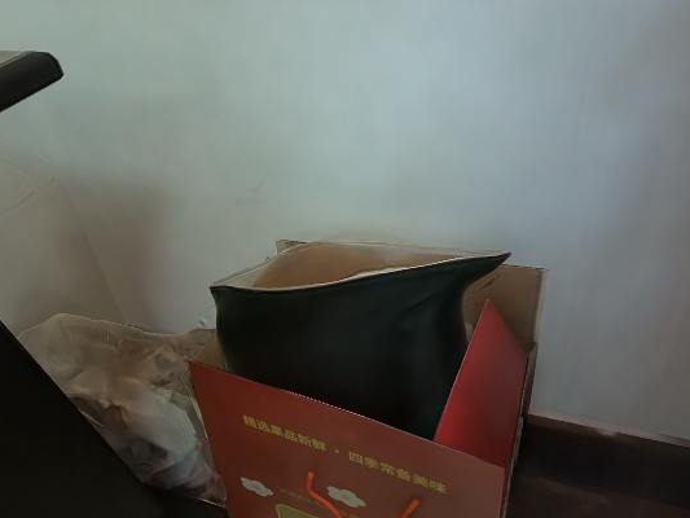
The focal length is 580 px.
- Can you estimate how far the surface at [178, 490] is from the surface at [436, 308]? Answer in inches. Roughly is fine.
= 17
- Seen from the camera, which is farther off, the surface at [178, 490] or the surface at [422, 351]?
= surface at [178, 490]
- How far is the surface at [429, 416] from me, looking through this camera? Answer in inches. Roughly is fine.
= 21
